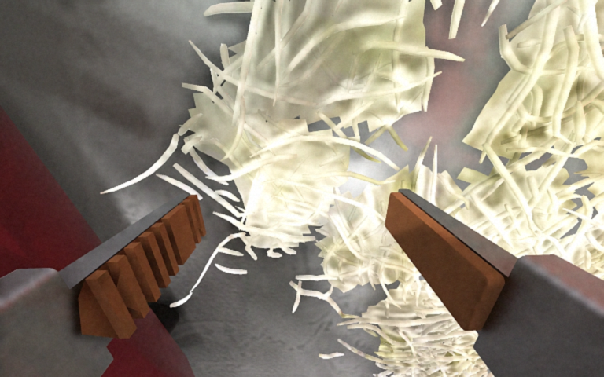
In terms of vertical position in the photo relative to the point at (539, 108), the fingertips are further down.
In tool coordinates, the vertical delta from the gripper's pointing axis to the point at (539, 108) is 0.03 meters up.
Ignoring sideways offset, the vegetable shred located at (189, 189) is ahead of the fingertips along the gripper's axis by 0.04 meters.
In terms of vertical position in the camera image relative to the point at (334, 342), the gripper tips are further up.
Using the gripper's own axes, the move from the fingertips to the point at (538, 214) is 0.15 meters right, 0.03 meters down and 0.04 meters forward.
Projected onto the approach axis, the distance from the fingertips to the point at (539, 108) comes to 0.04 meters.
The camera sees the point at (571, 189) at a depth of 0.11 meters.
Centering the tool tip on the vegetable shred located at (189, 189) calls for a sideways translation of 0.06 meters left.
